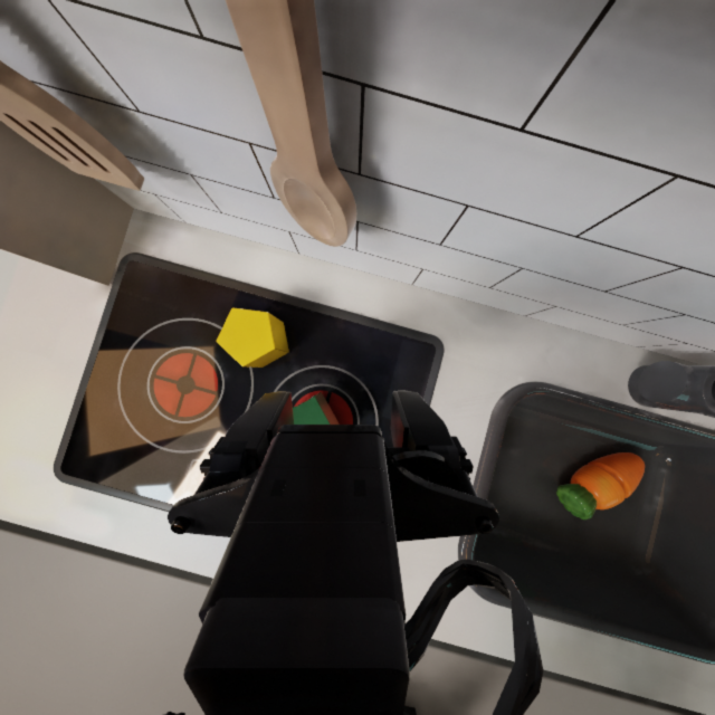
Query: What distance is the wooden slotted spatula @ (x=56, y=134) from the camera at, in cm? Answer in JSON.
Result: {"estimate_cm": 11.0}
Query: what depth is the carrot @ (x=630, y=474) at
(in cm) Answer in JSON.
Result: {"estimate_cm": 25.0}
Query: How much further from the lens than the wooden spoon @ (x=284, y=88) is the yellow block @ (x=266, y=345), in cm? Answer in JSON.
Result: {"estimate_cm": 11.6}
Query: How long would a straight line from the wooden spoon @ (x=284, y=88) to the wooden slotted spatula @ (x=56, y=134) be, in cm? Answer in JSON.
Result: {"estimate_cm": 11.9}
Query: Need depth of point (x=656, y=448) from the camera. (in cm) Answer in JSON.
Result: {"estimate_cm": 28.0}
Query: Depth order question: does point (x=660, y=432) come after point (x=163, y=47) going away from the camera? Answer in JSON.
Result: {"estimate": true}
